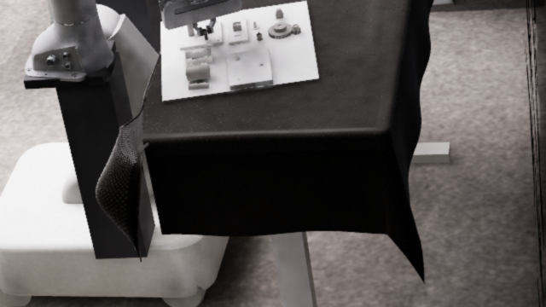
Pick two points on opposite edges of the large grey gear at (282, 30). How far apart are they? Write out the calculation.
True size ≈ 6.1 cm
Endpoints: (267, 30), (291, 30)
Size in pixels = 291 - 267 = 24 px
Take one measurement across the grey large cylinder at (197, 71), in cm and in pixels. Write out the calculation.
True size ≈ 6.0 cm
Endpoints: (185, 74), (209, 70)
Size in pixels = √((209 - 185)² + (74 - 70)²) = 24 px
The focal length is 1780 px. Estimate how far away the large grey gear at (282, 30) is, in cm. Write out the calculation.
Depth = focal length × true size / size in pixels = 1780 × 6.1 / 24 = 452.4 cm
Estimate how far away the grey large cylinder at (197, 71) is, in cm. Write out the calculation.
Depth = focal length × true size / size in pixels = 1780 × 6.0 / 24 = 445.0 cm
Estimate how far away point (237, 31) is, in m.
4.498
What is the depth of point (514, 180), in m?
5.183
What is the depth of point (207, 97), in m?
4.290
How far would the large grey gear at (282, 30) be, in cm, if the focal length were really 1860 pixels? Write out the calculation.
Depth = focal length × true size / size in pixels = 1860 × 6.1 / 24 = 472.8 cm
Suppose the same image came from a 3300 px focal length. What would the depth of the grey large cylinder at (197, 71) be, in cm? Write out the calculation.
Depth = focal length × true size / size in pixels = 3300 × 6.0 / 24 = 825.0 cm
